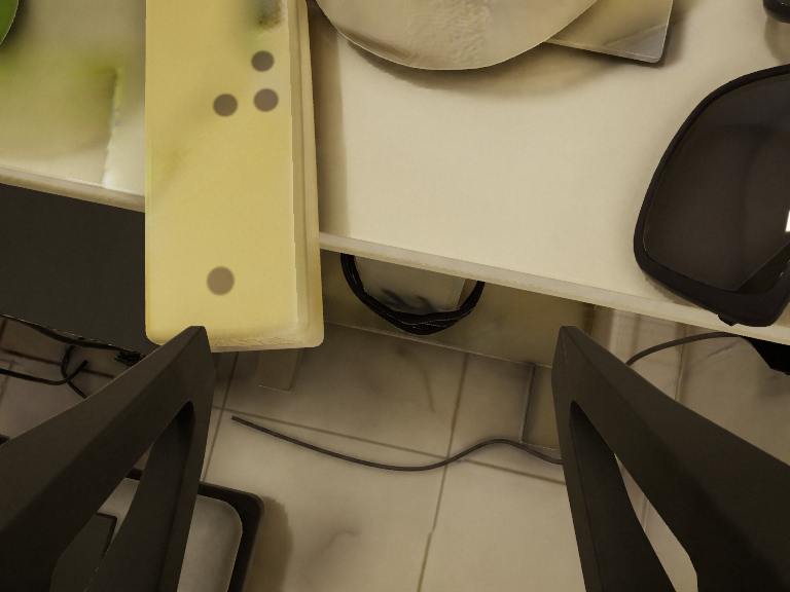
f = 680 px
How much left-right adjustment before the fingers are lined up with the spot at <476, 23>? I need it in inches. right by 0.9 inches
Horizontal alignment with the spot at <13, 180> requires moving which way, left or right? left
In this wrist-cam shot, is the spot at <767, 299> right of the fingers? Return a boolean. true
